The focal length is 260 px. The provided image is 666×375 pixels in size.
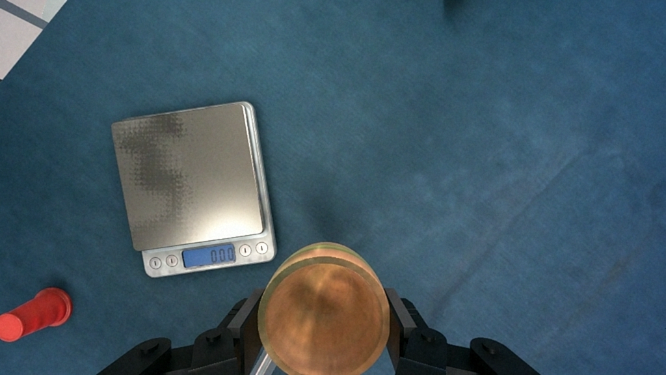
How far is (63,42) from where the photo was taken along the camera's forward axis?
0.201 m

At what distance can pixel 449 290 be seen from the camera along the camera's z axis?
20.9cm

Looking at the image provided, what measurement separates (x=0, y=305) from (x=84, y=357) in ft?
0.263

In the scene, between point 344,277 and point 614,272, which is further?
point 614,272

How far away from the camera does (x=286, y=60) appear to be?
0.201 meters

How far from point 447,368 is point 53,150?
30.1cm

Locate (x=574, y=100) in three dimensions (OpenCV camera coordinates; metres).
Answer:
(0.190, -0.068, 0.201)

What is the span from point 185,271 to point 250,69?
165 mm

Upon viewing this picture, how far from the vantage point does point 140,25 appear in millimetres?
200

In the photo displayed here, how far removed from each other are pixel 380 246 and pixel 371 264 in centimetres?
1.7

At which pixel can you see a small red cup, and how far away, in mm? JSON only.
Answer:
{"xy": [58, 307], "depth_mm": 203}

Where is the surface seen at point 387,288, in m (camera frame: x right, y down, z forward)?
(0.028, 0.051, 0.129)

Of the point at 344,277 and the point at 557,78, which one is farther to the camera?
the point at 557,78

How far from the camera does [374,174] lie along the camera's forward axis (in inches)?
8.06

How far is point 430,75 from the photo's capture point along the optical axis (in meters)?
0.201

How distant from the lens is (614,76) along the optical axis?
0.200 meters

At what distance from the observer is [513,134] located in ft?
0.665

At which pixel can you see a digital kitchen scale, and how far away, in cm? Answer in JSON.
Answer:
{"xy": [185, 167], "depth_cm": 18.7}
